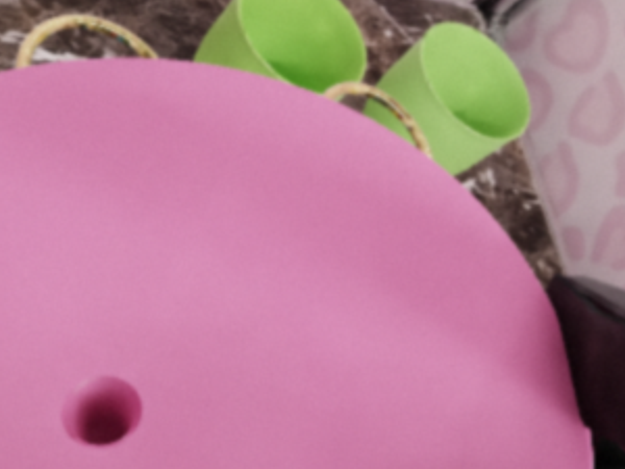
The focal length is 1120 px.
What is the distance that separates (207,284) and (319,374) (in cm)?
1.3

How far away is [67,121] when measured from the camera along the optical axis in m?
0.10

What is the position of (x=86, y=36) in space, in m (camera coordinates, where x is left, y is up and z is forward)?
(0.151, 0.132, 0.737)

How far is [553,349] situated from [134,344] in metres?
0.03

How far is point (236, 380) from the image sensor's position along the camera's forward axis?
0.298ft

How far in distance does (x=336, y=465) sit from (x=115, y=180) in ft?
0.11

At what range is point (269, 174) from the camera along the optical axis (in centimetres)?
10.2

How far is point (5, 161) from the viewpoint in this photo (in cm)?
10.1

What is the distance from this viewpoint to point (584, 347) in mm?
86

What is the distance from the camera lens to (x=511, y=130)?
2.260 ft

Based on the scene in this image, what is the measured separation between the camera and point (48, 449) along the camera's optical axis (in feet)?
0.28

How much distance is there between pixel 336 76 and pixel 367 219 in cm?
55.0

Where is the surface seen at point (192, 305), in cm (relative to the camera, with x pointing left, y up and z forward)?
(1.0, -0.6, 9.5)

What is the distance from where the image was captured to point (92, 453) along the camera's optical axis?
87 millimetres
